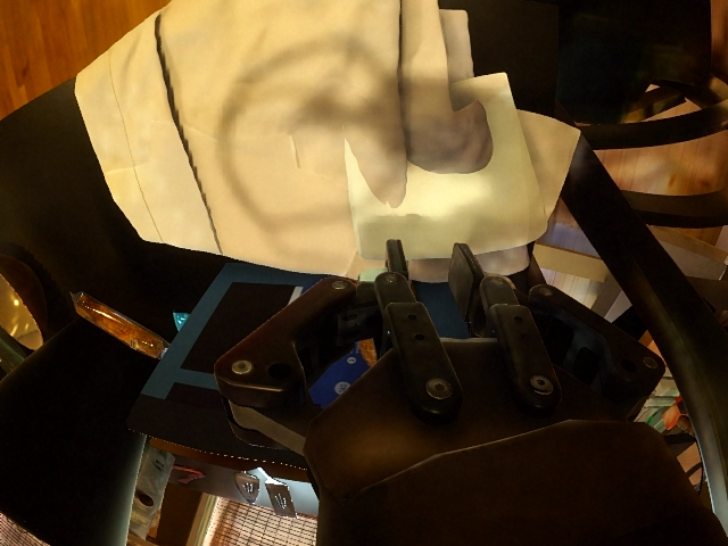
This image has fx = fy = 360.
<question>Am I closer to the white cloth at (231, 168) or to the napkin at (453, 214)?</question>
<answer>napkin</answer>
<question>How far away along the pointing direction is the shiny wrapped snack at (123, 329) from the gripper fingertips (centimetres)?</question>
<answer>12</answer>
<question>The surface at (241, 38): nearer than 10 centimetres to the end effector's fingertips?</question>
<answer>Nope.</answer>
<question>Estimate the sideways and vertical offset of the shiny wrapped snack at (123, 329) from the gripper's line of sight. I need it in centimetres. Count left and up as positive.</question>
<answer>[+31, -15]</answer>
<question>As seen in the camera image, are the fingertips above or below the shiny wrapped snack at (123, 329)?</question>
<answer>Above.</answer>
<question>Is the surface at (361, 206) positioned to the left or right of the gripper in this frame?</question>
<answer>left</answer>
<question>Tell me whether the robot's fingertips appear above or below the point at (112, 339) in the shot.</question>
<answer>Above.</answer>
